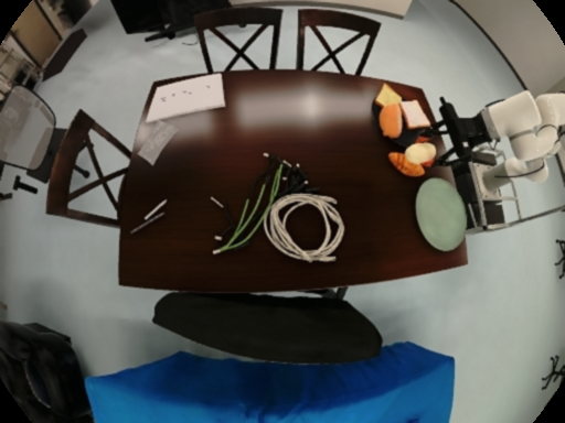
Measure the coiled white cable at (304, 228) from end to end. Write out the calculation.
Physical size ≈ 22.4 cm
Opposite edges: (264, 228), (344, 228)
Apparent size = 344 - 264 = 80 px
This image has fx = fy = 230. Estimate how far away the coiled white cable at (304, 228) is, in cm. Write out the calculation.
Distance from the camera = focal length * physical size / apparent size = 230 * 22.4 / 80 = 64.4 cm
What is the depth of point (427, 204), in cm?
66.6
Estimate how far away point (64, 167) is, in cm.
52.3
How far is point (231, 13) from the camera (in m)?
0.712
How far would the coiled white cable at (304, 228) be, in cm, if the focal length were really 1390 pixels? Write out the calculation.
Distance from the camera = focal length * physical size / apparent size = 1390 * 22.4 / 80 = 389.2 cm
